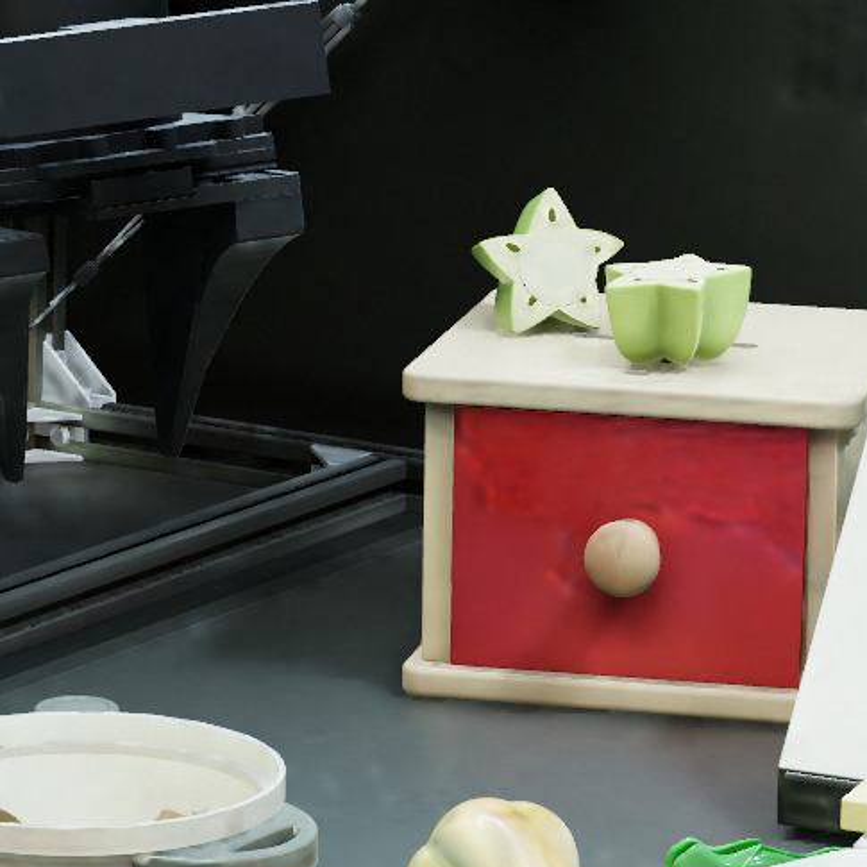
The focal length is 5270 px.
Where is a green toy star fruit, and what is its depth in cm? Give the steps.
Pixel: (563, 274)
Edge pixels: (495, 319), (604, 232)
Span in pixels = sqrt((604 - 495)^2 + (319 - 232)^2) = 139 px
True span ≈ 4.7 cm
Depth = focal length * true span / span in pixels = 5270 * 4.7 / 139 = 178.2 cm
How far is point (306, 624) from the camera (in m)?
1.81
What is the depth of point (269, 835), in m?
1.41
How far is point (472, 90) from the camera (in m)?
1.95
